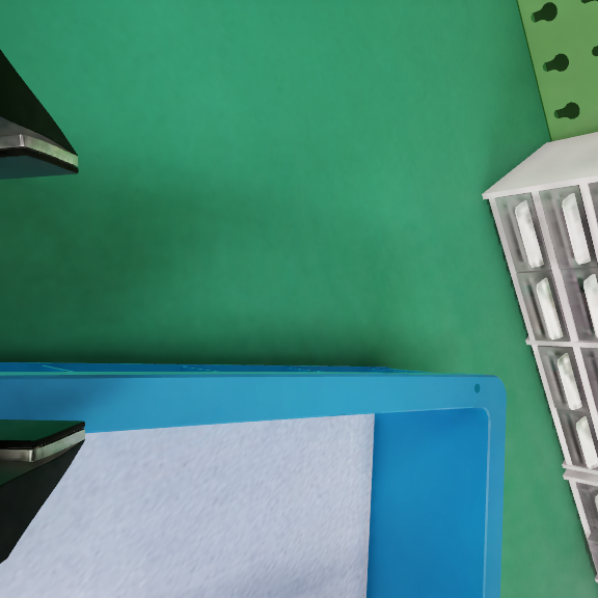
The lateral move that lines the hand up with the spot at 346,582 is 6.1 cm right.
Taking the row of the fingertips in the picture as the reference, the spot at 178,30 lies above it.
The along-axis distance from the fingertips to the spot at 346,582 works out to 26.8 cm.
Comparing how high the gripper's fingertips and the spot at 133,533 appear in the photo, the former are higher.
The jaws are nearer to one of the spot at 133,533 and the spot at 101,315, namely the spot at 101,315.
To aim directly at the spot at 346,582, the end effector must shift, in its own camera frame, down.
